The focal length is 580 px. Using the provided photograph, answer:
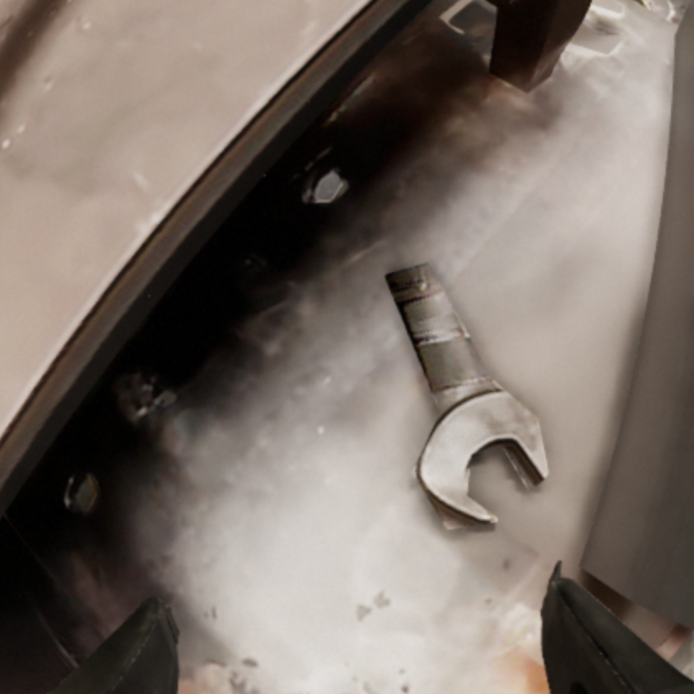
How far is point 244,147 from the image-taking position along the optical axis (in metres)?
0.11

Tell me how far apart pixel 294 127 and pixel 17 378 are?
0.08 meters

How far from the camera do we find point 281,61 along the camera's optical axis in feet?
0.36

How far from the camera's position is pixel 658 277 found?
0.24 metres

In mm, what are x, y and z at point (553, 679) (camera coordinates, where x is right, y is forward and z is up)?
(37, 88, -60)

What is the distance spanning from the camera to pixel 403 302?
10.34 inches

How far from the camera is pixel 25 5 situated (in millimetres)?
131

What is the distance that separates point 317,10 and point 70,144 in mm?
63

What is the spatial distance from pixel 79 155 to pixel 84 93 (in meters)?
0.02

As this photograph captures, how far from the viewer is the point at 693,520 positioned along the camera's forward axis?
0.479 ft

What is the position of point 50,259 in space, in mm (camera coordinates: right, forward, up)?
(-62, 108, 18)

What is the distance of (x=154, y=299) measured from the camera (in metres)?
0.12

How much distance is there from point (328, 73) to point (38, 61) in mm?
78

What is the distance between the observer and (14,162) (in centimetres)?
11.7

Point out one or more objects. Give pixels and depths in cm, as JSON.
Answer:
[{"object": "open-end wrench", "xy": [439, 338], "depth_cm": 25.7}]
